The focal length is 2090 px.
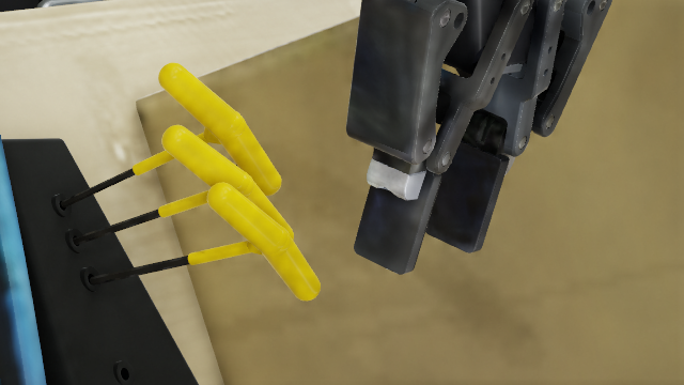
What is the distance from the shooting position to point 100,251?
2.882ft

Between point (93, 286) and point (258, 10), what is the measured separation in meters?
0.27

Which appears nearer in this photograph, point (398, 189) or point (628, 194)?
point (398, 189)

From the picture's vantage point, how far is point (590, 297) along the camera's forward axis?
87.4 centimetres

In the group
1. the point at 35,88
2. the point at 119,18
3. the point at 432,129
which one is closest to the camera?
the point at 432,129

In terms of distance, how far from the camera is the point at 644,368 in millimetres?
867

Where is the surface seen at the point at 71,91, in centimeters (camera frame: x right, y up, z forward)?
(-12.1, 4.5, 93.1)

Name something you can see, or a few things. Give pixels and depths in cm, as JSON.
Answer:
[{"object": "small hex key", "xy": [172, 77], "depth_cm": 81.0}]

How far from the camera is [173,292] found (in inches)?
37.67

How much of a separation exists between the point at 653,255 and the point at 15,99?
27.9 cm

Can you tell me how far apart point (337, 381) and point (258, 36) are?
21.9 centimetres

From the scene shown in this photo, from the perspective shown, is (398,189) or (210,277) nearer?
(398,189)

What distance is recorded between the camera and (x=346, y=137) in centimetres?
91.8

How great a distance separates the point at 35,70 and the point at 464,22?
0.980 ft

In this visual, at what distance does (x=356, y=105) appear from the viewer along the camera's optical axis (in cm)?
68.2

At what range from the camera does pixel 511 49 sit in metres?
0.70

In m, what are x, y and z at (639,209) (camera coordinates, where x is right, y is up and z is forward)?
(0.122, -0.007, 0.858)

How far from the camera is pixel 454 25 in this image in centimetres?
66.9
